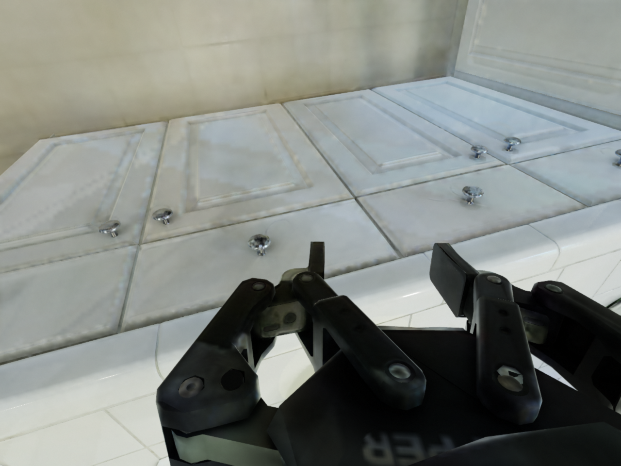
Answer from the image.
Measure the straight-line distance from point (338,239) to the counter door at (259,154).
1. 97.7 cm
2. 20.1 cm
3. 57.6 cm
4. 34.0 cm
-> 4. 34.0 cm
Length of the straight line joining point (254,13) and point (598,190)?
1. 94.9 cm
2. 57.0 cm
-> 1. 94.9 cm
I want to know how far point (220,403) is from point (358,314).
1. 2.6 cm
2. 4.4 cm
-> 2. 4.4 cm
